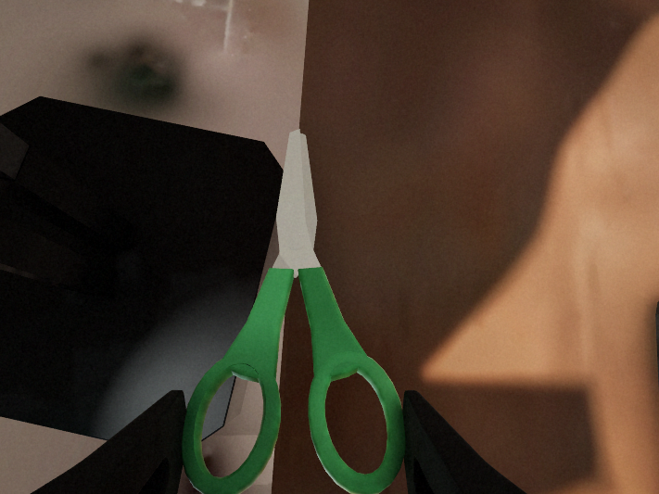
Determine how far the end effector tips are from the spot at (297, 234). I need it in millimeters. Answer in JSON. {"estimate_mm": 52}
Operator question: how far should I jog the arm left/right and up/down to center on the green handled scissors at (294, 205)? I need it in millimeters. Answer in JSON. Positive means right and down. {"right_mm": -2, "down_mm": -33}
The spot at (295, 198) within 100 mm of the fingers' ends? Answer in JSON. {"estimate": true}
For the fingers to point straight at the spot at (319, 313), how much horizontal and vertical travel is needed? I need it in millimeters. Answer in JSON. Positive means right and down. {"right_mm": 6, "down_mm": -14}
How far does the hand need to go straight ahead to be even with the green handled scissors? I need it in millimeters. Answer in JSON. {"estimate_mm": 56}
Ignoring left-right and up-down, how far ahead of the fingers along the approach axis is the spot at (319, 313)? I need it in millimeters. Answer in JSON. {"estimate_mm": 21}
